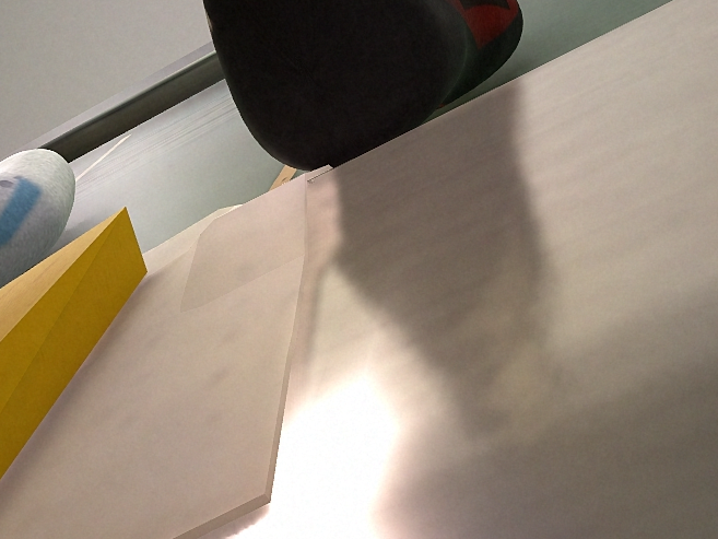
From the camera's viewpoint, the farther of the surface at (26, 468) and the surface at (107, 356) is the surface at (107, 356).
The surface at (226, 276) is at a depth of twenty-five centimetres.
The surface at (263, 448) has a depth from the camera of sixteen centimetres.
